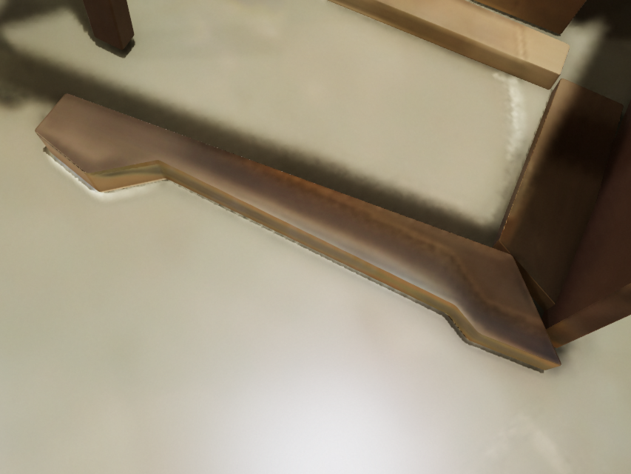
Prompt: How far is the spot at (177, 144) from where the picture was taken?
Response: 53.4 centimeters.

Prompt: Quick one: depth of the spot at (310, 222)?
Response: 51.8 centimeters.

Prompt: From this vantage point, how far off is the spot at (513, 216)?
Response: 54.4 centimeters.

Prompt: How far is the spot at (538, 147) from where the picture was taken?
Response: 56.7 centimeters.

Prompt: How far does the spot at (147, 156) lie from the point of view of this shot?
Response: 53.0 centimeters.

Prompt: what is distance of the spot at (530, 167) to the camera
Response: 56.0 centimeters.

